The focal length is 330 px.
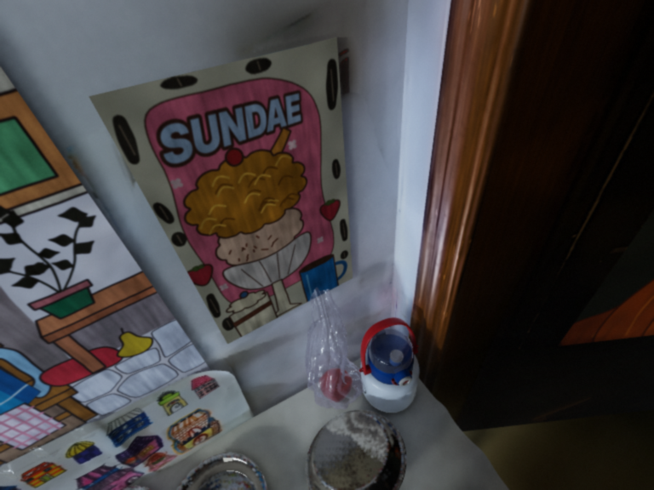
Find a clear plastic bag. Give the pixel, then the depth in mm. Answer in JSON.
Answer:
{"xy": [325, 365], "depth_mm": 525}

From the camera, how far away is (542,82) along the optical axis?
30.6 cm

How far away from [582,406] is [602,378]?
199mm

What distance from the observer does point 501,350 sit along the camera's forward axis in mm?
760

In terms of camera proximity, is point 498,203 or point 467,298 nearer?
point 498,203

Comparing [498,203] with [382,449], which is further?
[382,449]

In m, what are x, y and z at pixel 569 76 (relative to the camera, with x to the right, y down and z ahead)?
(0.238, -0.166, 0.322)

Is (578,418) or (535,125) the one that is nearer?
(535,125)

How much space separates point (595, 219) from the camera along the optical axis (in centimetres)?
50.6

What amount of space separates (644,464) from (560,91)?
4.257ft

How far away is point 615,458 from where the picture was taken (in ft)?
3.355

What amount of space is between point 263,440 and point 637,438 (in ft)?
4.046

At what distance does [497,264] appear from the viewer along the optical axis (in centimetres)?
49.5

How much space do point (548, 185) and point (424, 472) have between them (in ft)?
1.589

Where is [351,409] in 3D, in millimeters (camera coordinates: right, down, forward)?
(46, 313, 624)

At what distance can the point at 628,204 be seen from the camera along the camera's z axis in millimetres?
490

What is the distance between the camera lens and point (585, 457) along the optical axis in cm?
103.3

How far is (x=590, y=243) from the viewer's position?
541 millimetres
